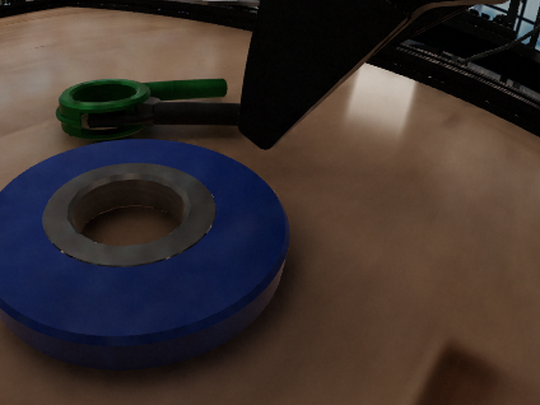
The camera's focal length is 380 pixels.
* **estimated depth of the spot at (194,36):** 28.9 centimeters
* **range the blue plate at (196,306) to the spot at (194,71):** 16.5 centimeters
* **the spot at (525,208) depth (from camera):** 12.4 centimeters
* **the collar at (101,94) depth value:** 12.6 centimeters
